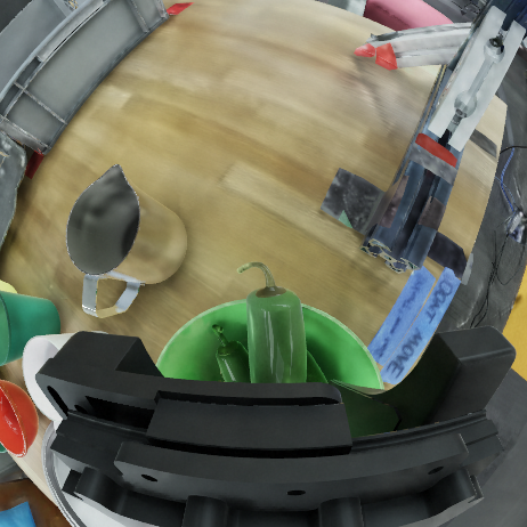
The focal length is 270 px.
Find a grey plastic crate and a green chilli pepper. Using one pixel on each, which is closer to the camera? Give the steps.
Grey plastic crate: pixel (69, 58), depth ≈ 19.6 cm
Green chilli pepper: pixel (281, 353), depth ≈ 13.2 cm
Compare the depths: 13.2 < 19.6
Closer to the camera: green chilli pepper
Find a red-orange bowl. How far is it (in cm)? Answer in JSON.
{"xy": [9, 418], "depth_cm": 21.0}
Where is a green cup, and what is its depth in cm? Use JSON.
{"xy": [29, 317], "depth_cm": 18.3}
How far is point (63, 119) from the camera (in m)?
0.253
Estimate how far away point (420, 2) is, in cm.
71.2
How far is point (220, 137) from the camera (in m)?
0.244
